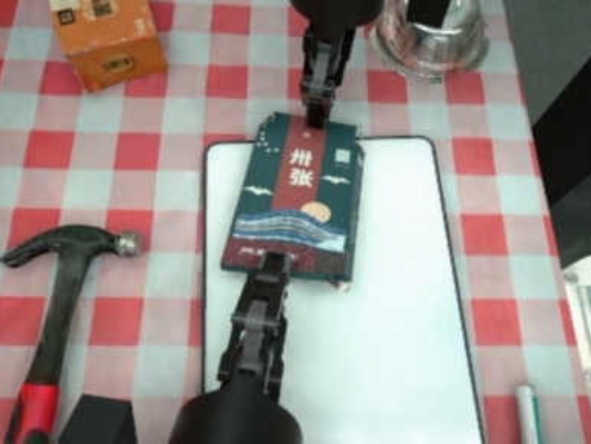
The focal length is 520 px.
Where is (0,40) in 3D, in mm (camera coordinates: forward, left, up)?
(545, 302, 186)

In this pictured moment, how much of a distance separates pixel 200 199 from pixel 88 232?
0.329ft

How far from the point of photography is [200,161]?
19.75 inches

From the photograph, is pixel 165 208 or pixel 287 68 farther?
pixel 287 68

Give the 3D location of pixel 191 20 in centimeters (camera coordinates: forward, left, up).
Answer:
(56.0, 11.1, 21.6)

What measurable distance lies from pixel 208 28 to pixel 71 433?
1.431 feet

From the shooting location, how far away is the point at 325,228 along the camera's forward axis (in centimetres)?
43.3

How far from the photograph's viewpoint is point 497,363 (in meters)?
0.436

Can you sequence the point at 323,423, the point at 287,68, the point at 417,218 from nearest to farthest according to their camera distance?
the point at 323,423 → the point at 417,218 → the point at 287,68

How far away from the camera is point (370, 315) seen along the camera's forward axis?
444 millimetres

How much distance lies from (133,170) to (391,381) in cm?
30.4

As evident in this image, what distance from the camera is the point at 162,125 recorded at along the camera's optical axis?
515 mm

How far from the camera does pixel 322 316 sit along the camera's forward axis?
44.3 cm

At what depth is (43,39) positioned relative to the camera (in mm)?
548

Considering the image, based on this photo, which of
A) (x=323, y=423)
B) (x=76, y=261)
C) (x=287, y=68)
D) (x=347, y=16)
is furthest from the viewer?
(x=287, y=68)

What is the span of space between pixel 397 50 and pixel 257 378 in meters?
0.384

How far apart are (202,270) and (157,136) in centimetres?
14.7

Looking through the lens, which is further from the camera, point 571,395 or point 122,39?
point 122,39

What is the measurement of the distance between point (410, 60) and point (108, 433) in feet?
1.452

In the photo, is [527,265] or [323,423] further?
[527,265]

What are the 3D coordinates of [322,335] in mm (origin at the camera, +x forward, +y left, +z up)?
(438, -23, -96)

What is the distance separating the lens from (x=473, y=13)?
20.34 inches

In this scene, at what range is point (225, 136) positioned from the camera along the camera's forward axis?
511 millimetres
